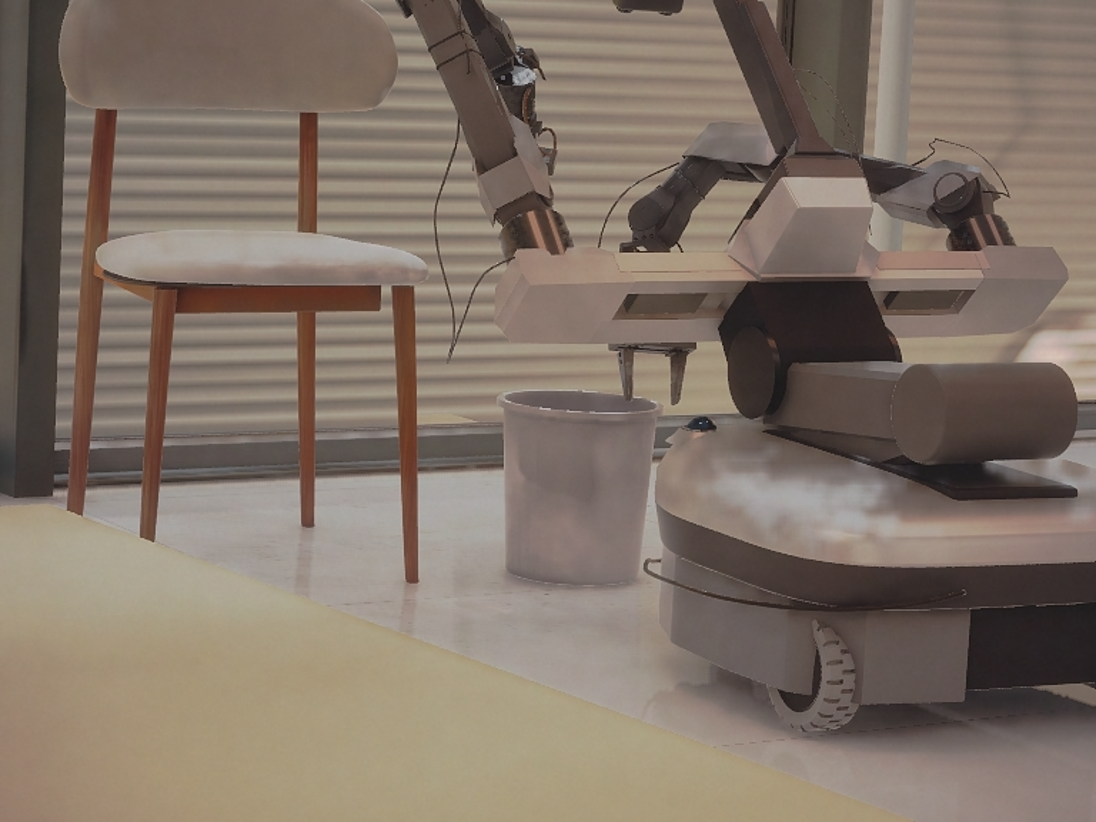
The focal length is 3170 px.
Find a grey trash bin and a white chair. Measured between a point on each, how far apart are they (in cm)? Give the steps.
Grey trash bin: pixel (588, 437), depth ≈ 423.6 cm
White chair: pixel (209, 276), depth ≈ 405.7 cm
Gap across the image ≈ 53.0 cm
Depth gap = 423.6 - 405.7 = 17.9 cm
Total distance = √(gap across the image² + depth gap²) = √(53.0² + 17.9²) = 55.9 cm
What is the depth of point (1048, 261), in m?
4.124
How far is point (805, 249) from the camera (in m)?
3.893
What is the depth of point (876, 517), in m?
3.443
